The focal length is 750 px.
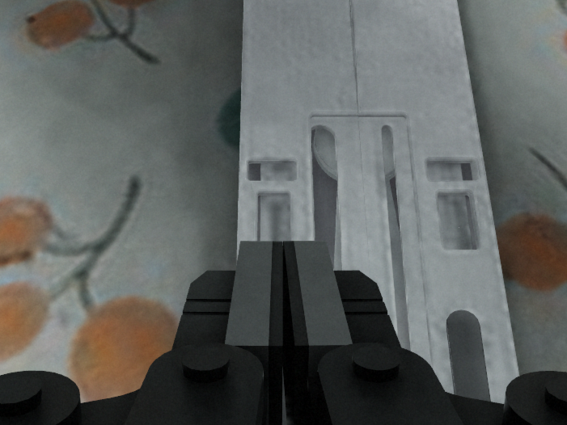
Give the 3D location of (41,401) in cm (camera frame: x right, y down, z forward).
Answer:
(-2.3, 1.8, 7.2)

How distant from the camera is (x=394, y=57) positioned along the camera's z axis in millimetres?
201

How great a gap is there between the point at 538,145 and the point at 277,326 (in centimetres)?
15.1

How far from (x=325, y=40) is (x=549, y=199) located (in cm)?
7.5

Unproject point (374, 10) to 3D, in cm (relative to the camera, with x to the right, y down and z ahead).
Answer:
(2.6, -5.6, 21.0)

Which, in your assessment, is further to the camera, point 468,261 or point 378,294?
point 468,261

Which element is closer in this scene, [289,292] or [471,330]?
[289,292]

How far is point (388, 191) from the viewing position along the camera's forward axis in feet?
0.608

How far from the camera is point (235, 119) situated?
0.221 m

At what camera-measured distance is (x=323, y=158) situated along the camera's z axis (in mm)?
188

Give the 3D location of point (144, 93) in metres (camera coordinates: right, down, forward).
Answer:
(-0.042, -0.036, 0.226)

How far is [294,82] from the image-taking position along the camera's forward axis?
0.644ft

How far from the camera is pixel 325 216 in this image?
0.193m

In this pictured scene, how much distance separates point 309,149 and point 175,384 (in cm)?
11.6

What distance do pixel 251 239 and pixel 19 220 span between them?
7.1cm

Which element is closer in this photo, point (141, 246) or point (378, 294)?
point (378, 294)

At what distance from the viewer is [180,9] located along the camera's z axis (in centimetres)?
24.5

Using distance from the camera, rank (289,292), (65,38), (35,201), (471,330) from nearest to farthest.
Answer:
1. (289,292)
2. (471,330)
3. (35,201)
4. (65,38)

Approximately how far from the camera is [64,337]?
0.606 ft

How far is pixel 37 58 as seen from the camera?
23.3 cm

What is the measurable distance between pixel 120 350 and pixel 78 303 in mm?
17

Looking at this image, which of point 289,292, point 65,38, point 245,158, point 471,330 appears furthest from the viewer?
point 65,38

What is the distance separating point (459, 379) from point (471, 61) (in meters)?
0.116
